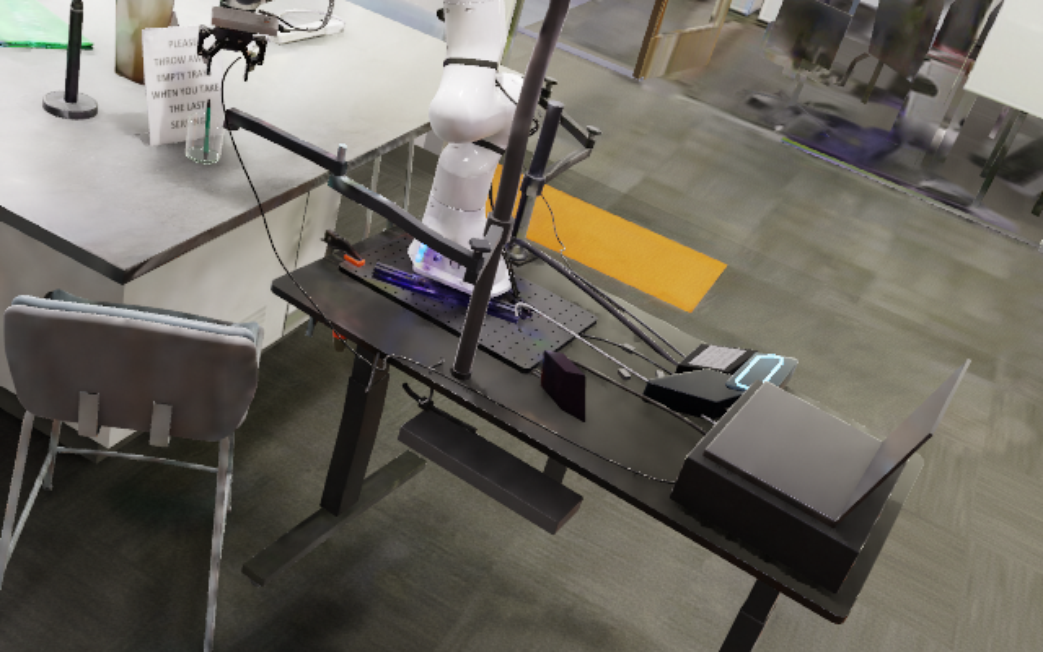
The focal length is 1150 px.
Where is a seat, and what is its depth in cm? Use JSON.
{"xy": [199, 375], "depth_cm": 222.3}
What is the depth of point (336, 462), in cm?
261.8
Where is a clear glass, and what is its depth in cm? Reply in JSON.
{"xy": [206, 152], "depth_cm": 255.7}
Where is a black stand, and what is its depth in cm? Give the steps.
Location: (56, 103)
Opposite edges: (70, 15), (70, 118)
Size in pixels = 118 - 15 = 103 px
True size ≈ 22.7 cm
Depth = focal length * true size / size in pixels = 1150 * 22.7 / 103 = 253.4 cm
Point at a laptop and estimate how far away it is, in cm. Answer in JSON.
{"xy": [812, 483], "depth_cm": 189.3}
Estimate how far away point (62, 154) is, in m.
2.44
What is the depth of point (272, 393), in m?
3.54
